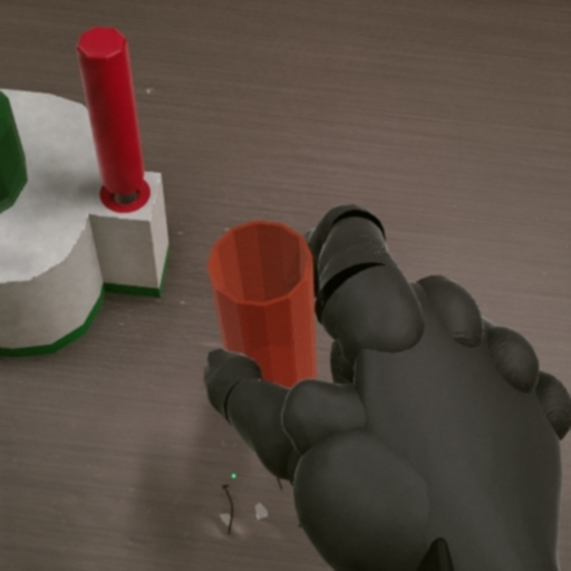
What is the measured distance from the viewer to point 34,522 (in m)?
0.42

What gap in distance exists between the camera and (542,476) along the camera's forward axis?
0.29 m

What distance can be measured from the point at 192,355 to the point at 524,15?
31.7 centimetres

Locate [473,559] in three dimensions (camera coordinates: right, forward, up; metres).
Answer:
(0.051, 0.264, -0.075)

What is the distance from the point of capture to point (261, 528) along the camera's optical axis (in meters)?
0.42

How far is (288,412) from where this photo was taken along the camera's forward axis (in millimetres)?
297

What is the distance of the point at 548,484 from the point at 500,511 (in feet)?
0.09

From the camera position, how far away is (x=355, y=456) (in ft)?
0.93

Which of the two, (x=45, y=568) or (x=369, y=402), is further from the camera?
(x=45, y=568)

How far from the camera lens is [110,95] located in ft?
1.23

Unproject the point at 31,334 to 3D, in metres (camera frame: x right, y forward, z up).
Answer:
(-0.117, 0.447, -0.022)

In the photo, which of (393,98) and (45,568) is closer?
(45,568)

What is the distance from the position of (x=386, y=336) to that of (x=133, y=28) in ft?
1.19

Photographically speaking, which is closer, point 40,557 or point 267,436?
point 267,436

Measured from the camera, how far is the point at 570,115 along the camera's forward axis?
56.4 centimetres

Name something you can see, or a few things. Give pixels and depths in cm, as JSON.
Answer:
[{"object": "red handle", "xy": [118, 136], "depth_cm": 39.4}]

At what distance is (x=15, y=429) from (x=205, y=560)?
0.353 feet

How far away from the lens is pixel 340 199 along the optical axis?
52.4cm
